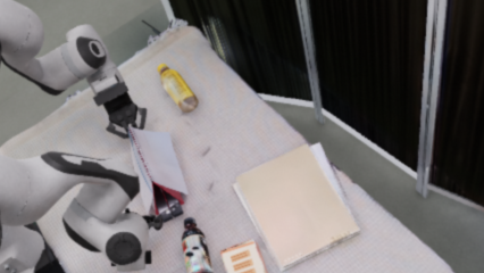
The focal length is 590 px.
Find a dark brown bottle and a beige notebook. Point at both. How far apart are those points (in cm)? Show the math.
Dark brown bottle: at (197, 243), depth ≈ 141.3 cm
Beige notebook: at (295, 189), depth ≈ 147.0 cm
Gap across the image ≈ 27.7 cm
Depth gap = 147.0 − 141.3 = 5.7 cm
Straight-line distance = √(gap across the image² + depth gap²) = √(27.7² + 5.7²) = 28.3 cm
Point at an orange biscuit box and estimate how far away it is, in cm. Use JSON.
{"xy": [251, 265], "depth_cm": 137.7}
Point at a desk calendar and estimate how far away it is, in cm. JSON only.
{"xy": [166, 171], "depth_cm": 152.0}
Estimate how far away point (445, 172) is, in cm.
200.4
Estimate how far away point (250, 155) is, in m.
1.576
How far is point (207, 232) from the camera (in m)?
1.490
